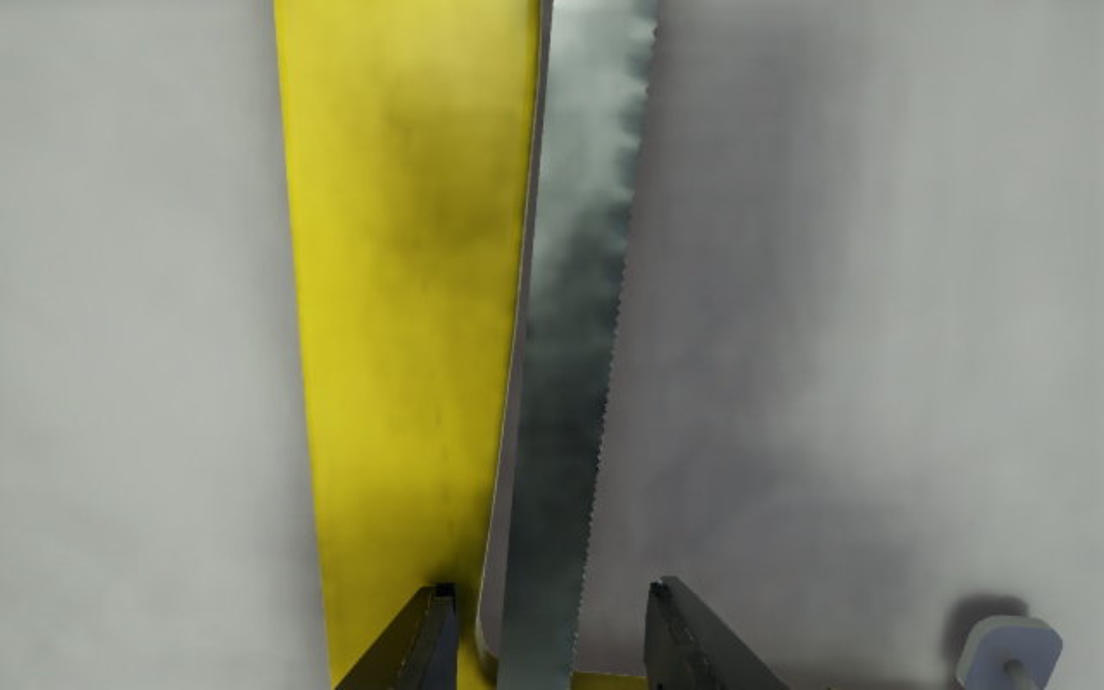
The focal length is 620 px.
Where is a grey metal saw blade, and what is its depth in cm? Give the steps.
Position in the image: (547, 447)
Edges: (526, 340), (615, 348)
Span in the image = sqrt((615 - 526)^2 + (348 - 340)^2) = 89 px
Real span: about 1.1 cm
Depth = focal length * real span / span in the image = 620 * 1.1 / 89 = 7.7 cm
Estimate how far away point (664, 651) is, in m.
0.08
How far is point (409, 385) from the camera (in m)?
0.08
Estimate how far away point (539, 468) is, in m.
0.09
